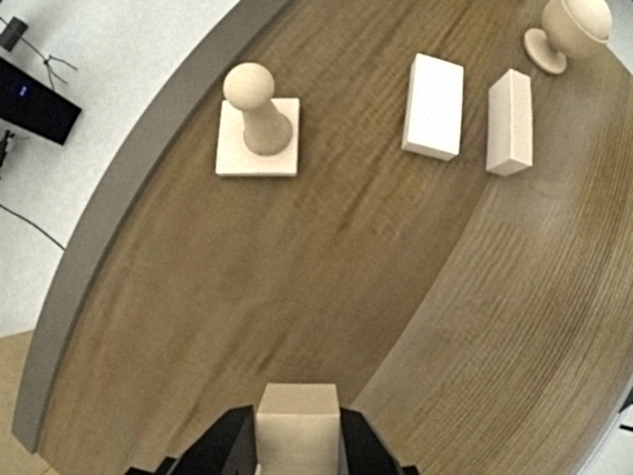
Q1. For the computer at (34, 106) and the cream ovoid at (593, 22), how much farther from the camera is the first?
1: 143.1 centimeters 2: 56.5 centimeters 3: 89.9 centimeters 4: 227.8 centimeters
A1. 2

Q2. How far off is the wooden block at (503, 93) from whoever took this picture?
1: 11.3 centimeters 2: 5.6 centimeters 3: 16.1 centimeters 4: 8.0 centimeters
A2. 3

Q3. delta depth the wooden cup at (551, 52) vs the wooden pawn at (261, 110)?
1: 2.3 centimeters 2: 4.4 centimeters
A3. 2

Q4. Using depth, how far is the wooden block at (503, 93) from the spot at (53, 366)?
1: 20.0 centimeters 2: 35.2 centimeters
A4. 2

Q5. Report the depth value at the spot at (58, 189).
1: 90.4 centimeters 2: 131.5 centimeters
A5. 1

